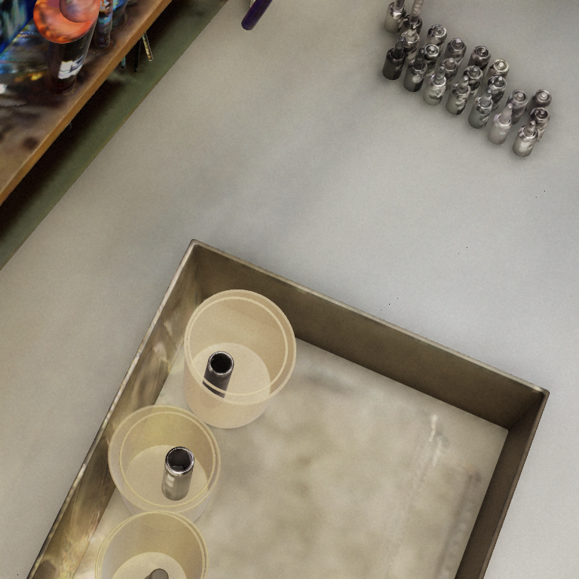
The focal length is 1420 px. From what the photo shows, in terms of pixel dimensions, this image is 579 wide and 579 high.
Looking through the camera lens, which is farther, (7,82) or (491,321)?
(491,321)

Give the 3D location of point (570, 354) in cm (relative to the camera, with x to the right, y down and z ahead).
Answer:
(18.6, 4.3, 94.1)

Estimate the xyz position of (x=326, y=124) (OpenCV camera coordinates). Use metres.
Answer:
(0.026, -0.117, 1.003)

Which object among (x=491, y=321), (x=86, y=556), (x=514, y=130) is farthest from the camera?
(x=514, y=130)

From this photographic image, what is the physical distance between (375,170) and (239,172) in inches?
3.74

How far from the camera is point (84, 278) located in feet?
3.049

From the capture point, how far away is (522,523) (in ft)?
2.903

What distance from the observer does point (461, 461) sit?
0.897 m

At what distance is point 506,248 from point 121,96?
0.288 m

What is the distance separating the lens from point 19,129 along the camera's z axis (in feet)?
2.794

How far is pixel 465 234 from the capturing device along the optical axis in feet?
3.196

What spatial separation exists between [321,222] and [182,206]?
95 millimetres

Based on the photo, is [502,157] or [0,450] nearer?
[0,450]

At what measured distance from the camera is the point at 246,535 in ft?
2.824

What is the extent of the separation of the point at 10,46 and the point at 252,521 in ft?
1.075

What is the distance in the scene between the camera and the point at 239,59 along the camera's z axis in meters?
1.020

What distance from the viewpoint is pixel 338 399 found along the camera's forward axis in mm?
907
